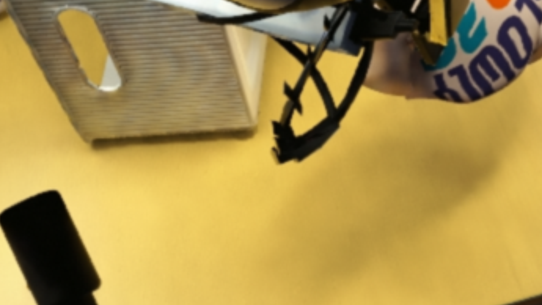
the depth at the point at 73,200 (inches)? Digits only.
35.0
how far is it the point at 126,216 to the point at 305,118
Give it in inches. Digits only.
7.3
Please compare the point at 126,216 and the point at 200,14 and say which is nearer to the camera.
point at 200,14
